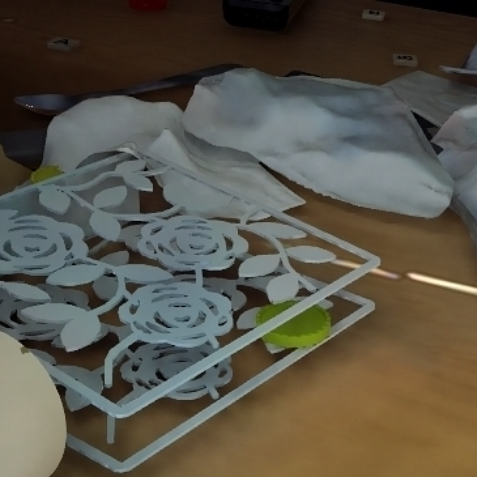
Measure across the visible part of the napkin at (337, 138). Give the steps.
Physical size ≈ 14.8 cm
Opposite edges: (185, 108), (440, 159)
Size in the image = sqrt((440 - 185)^2 + (159 - 108)^2) = 260 px
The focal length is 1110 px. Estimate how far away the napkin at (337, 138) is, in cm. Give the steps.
Depth = focal length * physical size / size in the image = 1110 * 14.8 / 260 = 63.2 cm
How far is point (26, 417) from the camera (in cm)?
34.1
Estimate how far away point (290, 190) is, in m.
0.629
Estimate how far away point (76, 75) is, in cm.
76.3
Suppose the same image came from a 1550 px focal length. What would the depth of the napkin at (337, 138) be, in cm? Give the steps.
Depth = focal length * physical size / size in the image = 1550 * 14.8 / 260 = 88.2 cm
